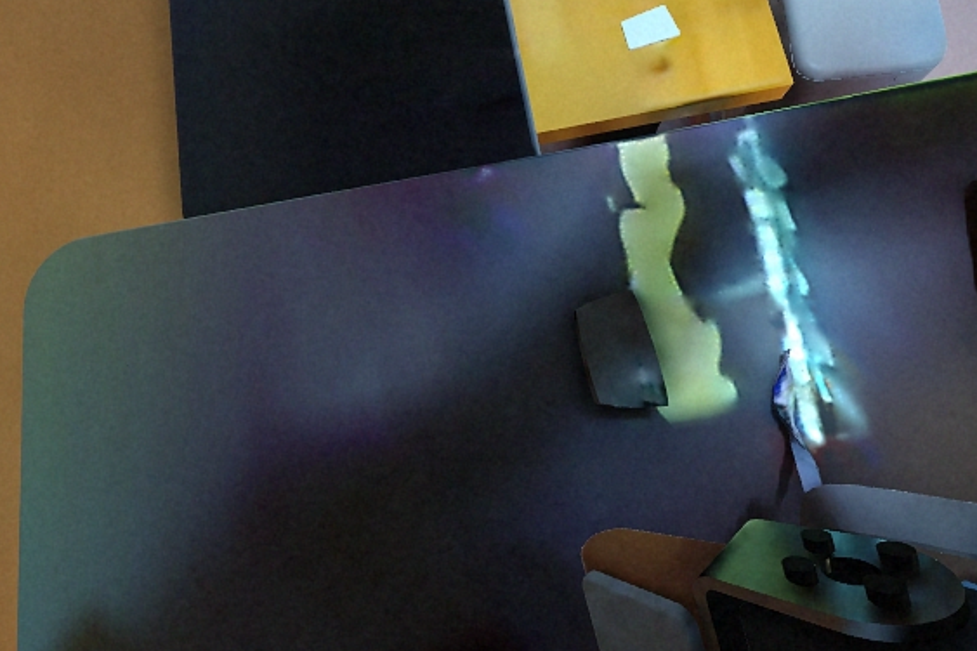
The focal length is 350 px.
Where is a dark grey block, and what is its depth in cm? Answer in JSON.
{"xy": [622, 355], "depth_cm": 13.7}
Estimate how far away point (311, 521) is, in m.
0.147
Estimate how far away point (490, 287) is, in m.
0.153
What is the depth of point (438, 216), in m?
0.158
